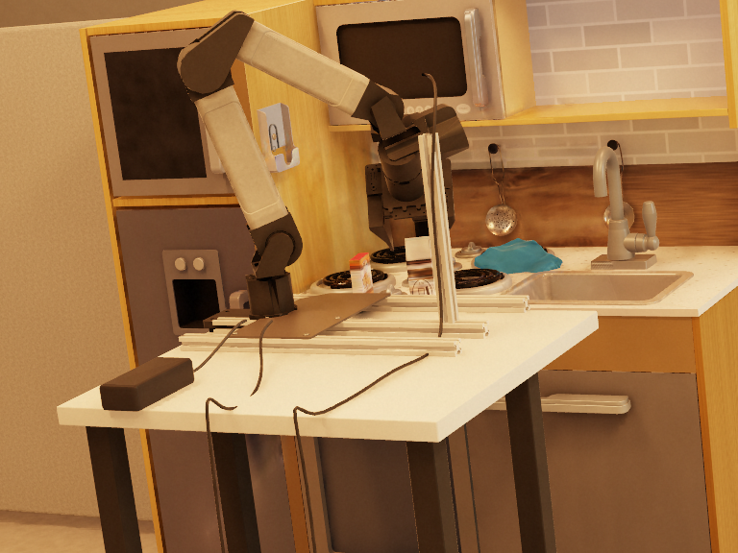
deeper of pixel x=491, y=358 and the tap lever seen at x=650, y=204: The tap lever seen at x=650, y=204.
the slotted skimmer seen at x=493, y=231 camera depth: 3.23 m.
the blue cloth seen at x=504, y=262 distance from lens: 3.07 m.
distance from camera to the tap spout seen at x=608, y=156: 2.93 m.
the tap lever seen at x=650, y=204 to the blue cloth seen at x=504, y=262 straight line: 0.25 m.
